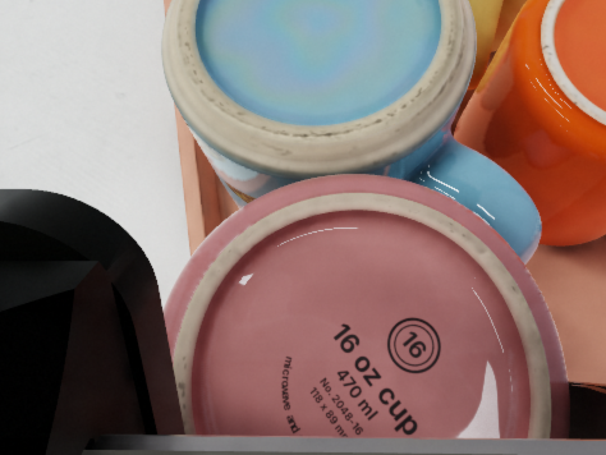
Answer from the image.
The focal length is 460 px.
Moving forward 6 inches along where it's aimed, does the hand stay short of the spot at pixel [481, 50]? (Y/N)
N
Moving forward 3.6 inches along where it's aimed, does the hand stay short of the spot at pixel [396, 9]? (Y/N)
N
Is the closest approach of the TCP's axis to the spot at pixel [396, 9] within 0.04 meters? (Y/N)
N
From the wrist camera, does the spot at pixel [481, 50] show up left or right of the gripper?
Right
